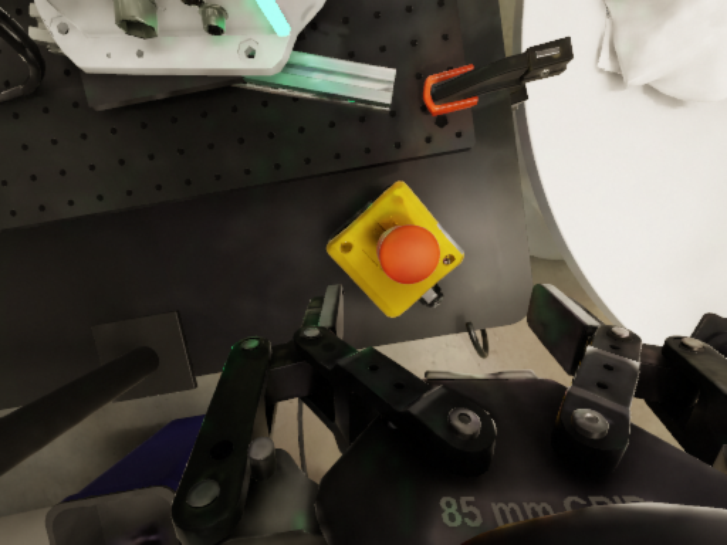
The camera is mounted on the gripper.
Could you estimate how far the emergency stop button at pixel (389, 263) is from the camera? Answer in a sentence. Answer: In this image, the depth of the emergency stop button at pixel (389, 263) is roughly 8.3 in.
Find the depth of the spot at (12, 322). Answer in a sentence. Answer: From the lens, the spot at (12, 322) is about 12.7 in away.
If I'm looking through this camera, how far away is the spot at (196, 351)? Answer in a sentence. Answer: Relative to the camera, the spot at (196, 351) sits at a depth of 12.8 in.
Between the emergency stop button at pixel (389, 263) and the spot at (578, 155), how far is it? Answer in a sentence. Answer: distance from the spot at (578, 155) to the emergency stop button at pixel (389, 263) is roughly 11.7 in
